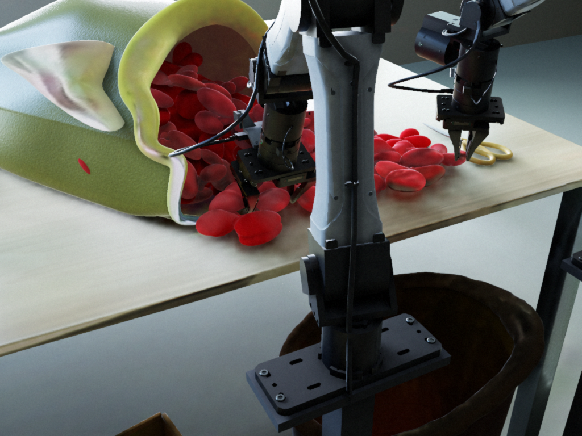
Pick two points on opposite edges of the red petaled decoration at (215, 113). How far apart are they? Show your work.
Physical size ≈ 7.4 cm
Opposite edges: (214, 133), (217, 90)
Apparent size = √((217 − 214)² + (133 − 90)²) = 43 px
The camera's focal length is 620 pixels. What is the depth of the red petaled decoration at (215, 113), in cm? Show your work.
Distance from the camera = focal length × physical size ÷ apparent size = 620 × 7.4 ÷ 43 = 106.7 cm
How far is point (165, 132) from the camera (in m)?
1.020
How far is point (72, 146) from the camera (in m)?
0.986
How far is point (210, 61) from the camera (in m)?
1.305
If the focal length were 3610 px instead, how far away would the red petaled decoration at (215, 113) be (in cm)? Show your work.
Distance from the camera = focal length × physical size ÷ apparent size = 3610 × 7.4 ÷ 43 = 621.3 cm
